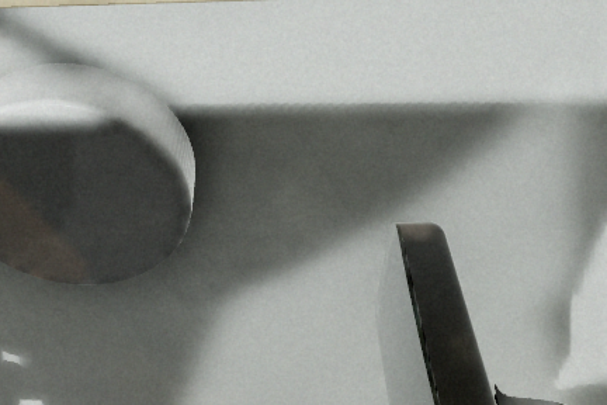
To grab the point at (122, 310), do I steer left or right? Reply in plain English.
In the photo, the point at (122, 310) is found to the left of the gripper.
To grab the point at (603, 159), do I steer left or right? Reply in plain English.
In the photo, the point at (603, 159) is found to the right of the gripper.
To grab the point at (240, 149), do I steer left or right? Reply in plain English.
In the photo, the point at (240, 149) is found to the right of the gripper.
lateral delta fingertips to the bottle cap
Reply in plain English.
Compared with the fingertips, the bottle cap sits off to the side by 0.8 centimetres to the left.
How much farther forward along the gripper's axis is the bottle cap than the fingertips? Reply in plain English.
Depth-wise, along the approach, the bottle cap lies in front of the fingers by 0.7 centimetres.
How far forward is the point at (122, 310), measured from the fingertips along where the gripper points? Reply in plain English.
The forward distance from the fingertips along the tool axis to the point at (122, 310) is 1.7 centimetres.
